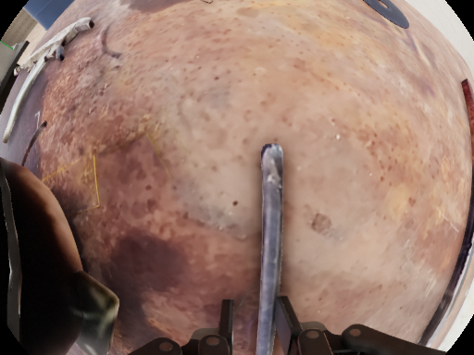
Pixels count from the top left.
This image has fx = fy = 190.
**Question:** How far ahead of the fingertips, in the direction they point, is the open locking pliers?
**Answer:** around 0.7 centimeters

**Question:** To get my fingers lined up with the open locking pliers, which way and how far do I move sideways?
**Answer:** 22.6 centimeters to the left

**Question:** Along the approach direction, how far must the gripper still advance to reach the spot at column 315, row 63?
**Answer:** around 1.3 centimeters

